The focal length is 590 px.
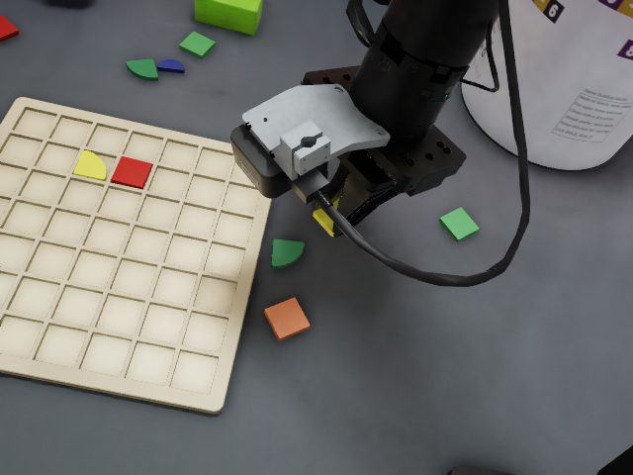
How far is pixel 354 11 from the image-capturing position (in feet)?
1.13

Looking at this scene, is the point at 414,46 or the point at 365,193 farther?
the point at 365,193

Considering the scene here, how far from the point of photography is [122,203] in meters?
0.46

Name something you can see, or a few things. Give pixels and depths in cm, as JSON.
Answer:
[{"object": "green quarter round tile", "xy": [141, 70], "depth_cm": 52.9}, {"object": "orange square tile", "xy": [280, 315], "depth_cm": 42.5}, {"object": "green square tile", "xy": [459, 228], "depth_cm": 49.6}, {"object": "red square tile", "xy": [127, 171], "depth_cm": 46.5}, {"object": "yellow quarter round tile", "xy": [84, 169], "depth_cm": 45.9}]

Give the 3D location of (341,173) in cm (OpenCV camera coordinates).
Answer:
(1.9, -4.7, 43.3)

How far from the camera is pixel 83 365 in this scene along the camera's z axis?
0.38m

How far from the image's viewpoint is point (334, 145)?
32.3 centimetres

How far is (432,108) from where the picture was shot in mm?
342

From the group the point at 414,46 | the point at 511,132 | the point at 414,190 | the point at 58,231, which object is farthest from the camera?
the point at 511,132

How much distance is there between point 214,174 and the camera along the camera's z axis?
0.48 metres

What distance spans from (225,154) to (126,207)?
95mm

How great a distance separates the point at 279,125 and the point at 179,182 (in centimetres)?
17.2

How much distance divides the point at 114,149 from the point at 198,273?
13.6 centimetres

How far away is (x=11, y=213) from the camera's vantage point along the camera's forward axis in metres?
0.43

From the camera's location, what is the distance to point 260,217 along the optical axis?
1.528 ft

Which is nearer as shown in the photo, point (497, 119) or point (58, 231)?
point (58, 231)

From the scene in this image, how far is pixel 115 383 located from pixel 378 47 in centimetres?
26.4

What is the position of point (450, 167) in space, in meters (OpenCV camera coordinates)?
(0.084, -0.044, 0.366)
